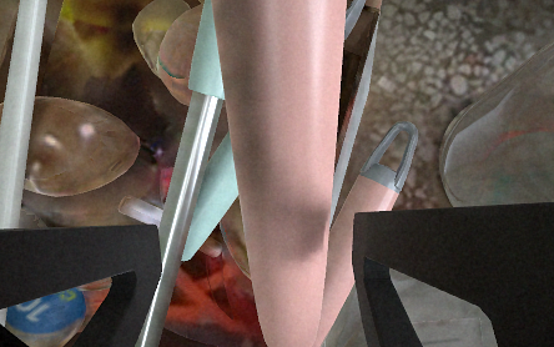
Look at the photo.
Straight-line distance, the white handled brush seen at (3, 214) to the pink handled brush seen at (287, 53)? Around 9.5 inches
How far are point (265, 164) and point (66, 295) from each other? Around 11.4 inches
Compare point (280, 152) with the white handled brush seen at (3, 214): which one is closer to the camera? Point (280, 152)
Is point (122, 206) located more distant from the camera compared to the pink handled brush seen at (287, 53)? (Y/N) Y
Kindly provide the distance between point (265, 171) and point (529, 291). Around 2.3 inches
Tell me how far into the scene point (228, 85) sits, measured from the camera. Around 2.8 inches
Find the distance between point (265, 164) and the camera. Around 3.0 inches
